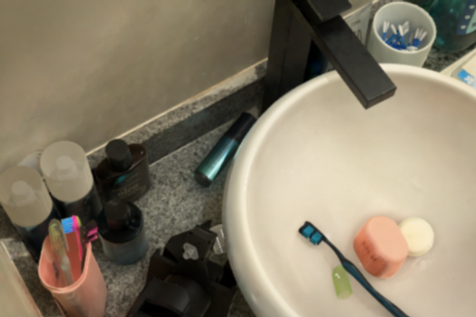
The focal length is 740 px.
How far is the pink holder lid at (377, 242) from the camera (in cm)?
85.1
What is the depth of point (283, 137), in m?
0.857
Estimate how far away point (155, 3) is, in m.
0.715
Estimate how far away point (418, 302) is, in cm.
85.5
